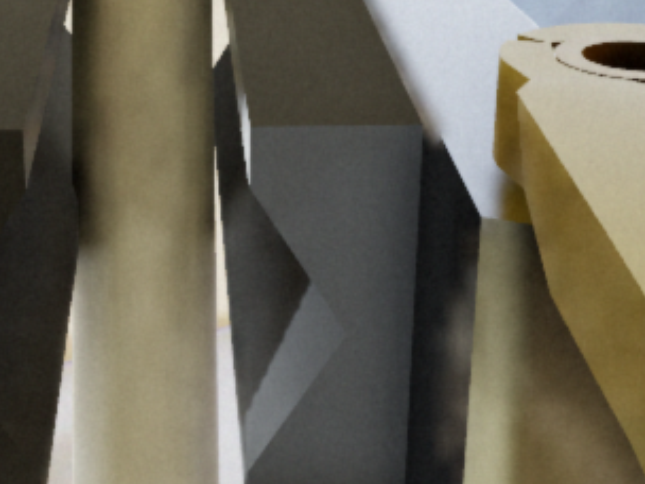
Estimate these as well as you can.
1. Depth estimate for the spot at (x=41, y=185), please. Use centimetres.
10.0 cm
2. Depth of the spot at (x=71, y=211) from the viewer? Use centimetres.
10.3 cm
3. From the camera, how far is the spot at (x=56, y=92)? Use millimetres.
117 mm
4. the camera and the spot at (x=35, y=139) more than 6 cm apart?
Yes
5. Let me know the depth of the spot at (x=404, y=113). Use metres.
0.070 m
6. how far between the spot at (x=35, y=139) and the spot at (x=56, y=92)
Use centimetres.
4.5 cm
